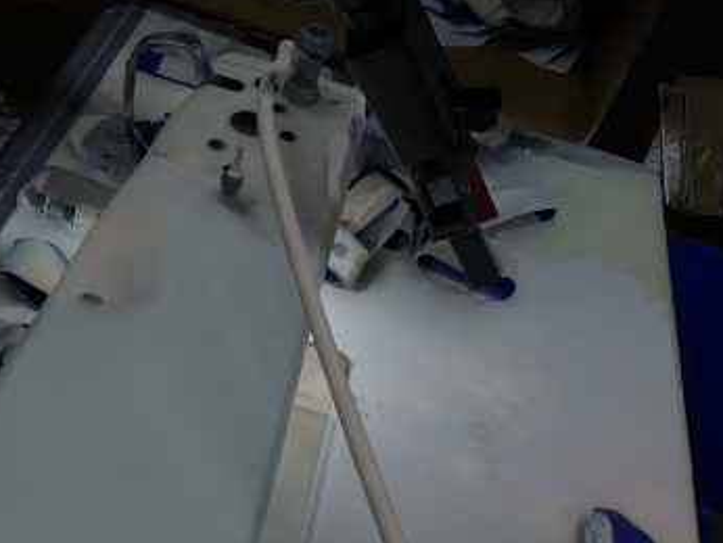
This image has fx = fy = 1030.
Find the depth of the spot at pixel (698, 362). Round it. 110 cm
Where along the depth axis is the spot at pixel (115, 65), counting from the camera? Round it. 92 cm
Quick check: how far is the spot at pixel (272, 266) from the spot at pixel (88, 412)? Round it. 11 cm
In terms of depth, which comes first from the camera: the spot at pixel (531, 473) or the spot at pixel (88, 458)? the spot at pixel (88, 458)
